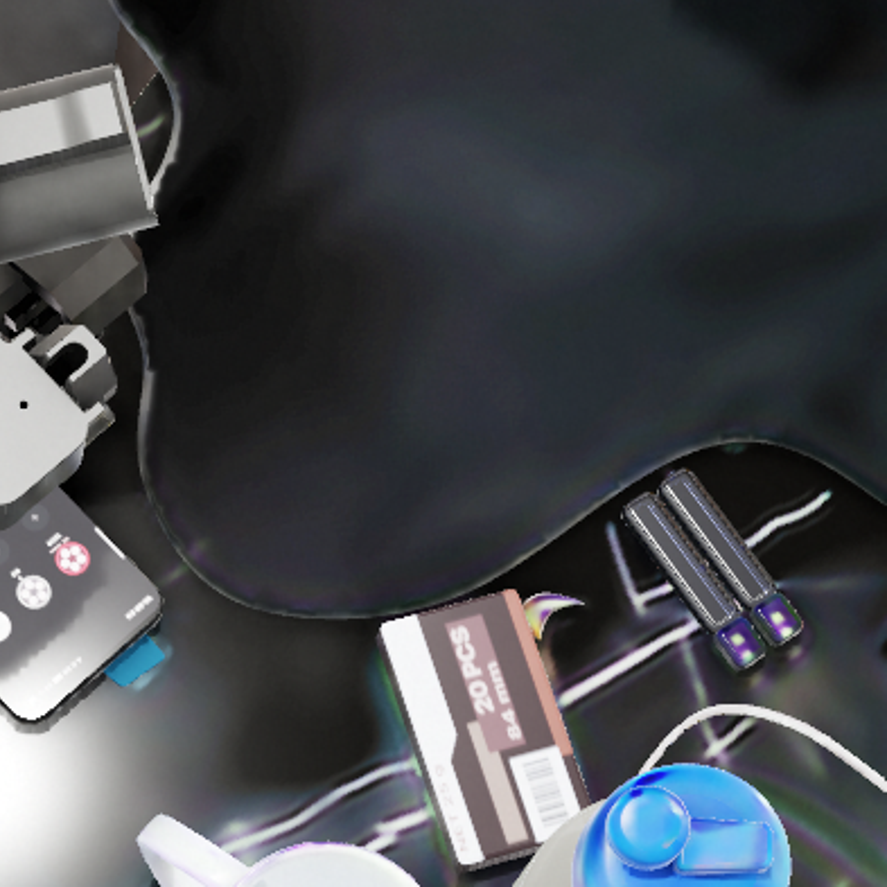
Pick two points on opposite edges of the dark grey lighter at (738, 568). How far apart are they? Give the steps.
True size ~ 7.6 cm
Edge pixels: (669, 476), (790, 638)
Size in pixels = sqrt((790 - 669)**2 + (638 - 476)**2) = 202 px
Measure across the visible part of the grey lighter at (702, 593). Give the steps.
True size ~ 7.6 cm
Edge pixels: (632, 498), (753, 662)
Size in pixels = sqrt((753 - 632)**2 + (662 - 498)**2) = 204 px
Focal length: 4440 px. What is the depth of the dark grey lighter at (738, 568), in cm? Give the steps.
Distance = focal length * true size / size in pixels = 4440 * 7.6 / 202 = 167.0 cm
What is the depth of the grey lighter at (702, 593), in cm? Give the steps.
Distance = focal length * true size / size in pixels = 4440 * 7.6 / 204 = 165.4 cm
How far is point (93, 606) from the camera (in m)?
1.644
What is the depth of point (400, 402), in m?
1.673
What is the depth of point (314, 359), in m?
1.679
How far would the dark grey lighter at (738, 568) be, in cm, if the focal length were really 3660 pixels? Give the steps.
Distance = focal length * true size / size in pixels = 3660 * 7.6 / 202 = 137.7 cm
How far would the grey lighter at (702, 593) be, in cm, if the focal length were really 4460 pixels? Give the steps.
Distance = focal length * true size / size in pixels = 4460 * 7.6 / 204 = 166.2 cm
